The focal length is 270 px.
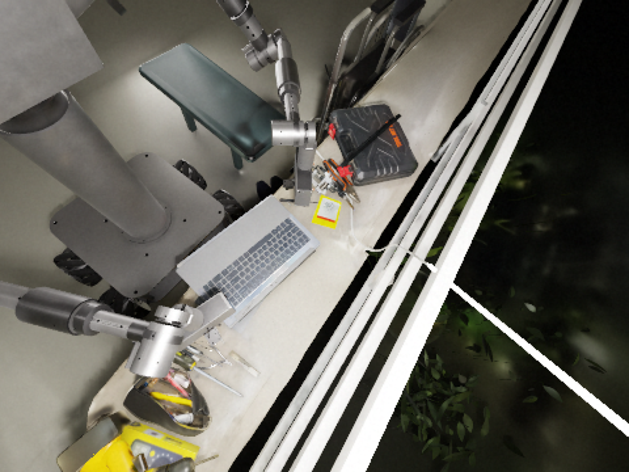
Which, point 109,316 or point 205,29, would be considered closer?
point 109,316

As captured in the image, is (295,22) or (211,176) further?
(295,22)

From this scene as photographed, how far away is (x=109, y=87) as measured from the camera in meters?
1.609

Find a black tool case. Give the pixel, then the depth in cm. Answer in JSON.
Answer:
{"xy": [381, 159], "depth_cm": 93.2}

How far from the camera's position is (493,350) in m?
1.432

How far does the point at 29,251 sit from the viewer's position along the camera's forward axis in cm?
120.6

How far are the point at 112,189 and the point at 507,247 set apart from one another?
6.667 ft

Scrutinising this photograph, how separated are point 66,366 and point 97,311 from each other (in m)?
1.009

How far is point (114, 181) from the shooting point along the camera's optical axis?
0.722 m

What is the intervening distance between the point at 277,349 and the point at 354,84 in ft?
4.005

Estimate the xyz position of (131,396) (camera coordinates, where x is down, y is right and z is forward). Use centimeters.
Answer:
(37.7, -42.8, 61.6)

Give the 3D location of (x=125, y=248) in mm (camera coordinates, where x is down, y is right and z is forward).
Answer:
(48, -715, 993)

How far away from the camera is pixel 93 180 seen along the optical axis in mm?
671

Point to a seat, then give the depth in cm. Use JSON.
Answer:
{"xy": [171, 76], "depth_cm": 130.5}

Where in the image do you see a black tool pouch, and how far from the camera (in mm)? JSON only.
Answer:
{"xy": [147, 405], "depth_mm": 609}

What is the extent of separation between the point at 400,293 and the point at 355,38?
239.5 cm

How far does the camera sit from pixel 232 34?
1943mm

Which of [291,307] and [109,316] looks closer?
[109,316]

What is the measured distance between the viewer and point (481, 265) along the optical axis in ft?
5.299

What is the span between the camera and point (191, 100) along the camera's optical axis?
1.271 m
